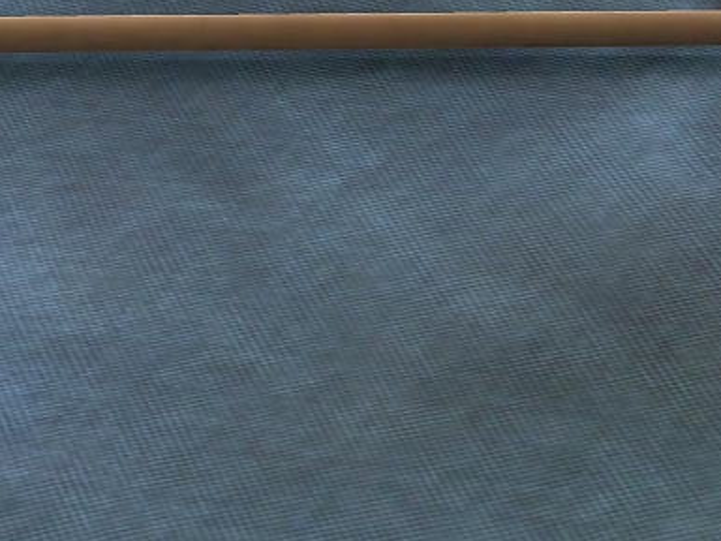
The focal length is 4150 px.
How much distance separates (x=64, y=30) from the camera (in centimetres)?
78.1

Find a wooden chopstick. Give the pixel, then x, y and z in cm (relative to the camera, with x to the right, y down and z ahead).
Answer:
(582, 25), at (4.1, -4.5, 77.2)

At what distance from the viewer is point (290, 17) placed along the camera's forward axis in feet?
2.553

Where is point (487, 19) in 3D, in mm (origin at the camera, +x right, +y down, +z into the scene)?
(24, -47, 774)

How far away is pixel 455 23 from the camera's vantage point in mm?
774

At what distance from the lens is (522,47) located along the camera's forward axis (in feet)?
2.547

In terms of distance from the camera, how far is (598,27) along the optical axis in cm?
77.2

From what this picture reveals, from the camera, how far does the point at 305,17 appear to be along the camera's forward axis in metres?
0.778

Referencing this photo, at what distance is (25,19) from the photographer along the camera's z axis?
78.3 cm

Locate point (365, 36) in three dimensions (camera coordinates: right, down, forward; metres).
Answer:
(0.001, -0.044, 0.776)

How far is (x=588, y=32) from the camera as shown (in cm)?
77.2
